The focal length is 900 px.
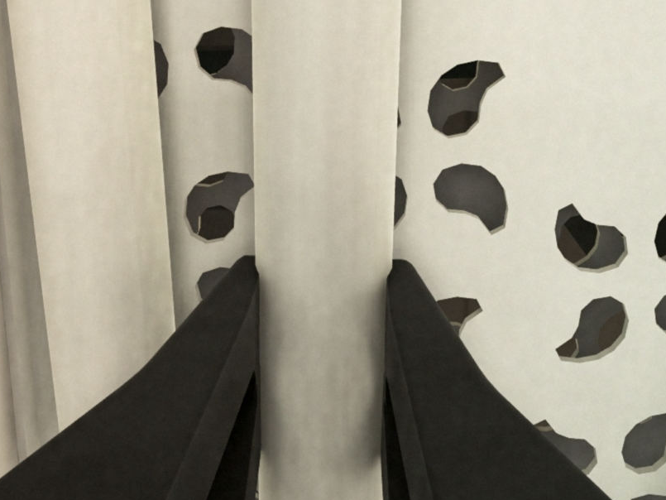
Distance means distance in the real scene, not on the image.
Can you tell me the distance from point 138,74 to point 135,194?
0.01 metres

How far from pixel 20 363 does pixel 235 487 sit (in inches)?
1.72

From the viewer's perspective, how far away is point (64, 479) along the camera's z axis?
66mm

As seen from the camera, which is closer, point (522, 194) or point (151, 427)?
point (151, 427)

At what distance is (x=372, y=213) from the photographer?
10.1cm

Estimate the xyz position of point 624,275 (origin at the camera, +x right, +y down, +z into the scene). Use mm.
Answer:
(41, 4, 126)

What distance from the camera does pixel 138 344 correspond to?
11.5 centimetres

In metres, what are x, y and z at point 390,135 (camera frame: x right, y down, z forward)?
(0.007, -0.013, 0.101)

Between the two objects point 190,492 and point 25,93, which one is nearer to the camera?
point 190,492

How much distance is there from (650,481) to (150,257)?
8.2cm

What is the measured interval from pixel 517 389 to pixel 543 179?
0.03 m

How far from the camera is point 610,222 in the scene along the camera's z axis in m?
0.12

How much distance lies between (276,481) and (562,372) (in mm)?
45

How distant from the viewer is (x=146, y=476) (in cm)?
6.6

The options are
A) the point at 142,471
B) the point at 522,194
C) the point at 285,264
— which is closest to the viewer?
the point at 142,471

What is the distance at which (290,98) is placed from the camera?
0.10 metres

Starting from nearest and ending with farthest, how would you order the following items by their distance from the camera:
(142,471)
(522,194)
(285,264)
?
(142,471) → (285,264) → (522,194)

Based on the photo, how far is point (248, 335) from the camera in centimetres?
9.8

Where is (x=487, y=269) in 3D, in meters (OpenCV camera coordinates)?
(0.022, 0.003, 0.126)

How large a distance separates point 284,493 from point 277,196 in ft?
0.12

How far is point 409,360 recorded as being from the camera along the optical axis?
0.09 meters

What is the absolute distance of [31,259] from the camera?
12.8cm

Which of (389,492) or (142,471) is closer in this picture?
(142,471)
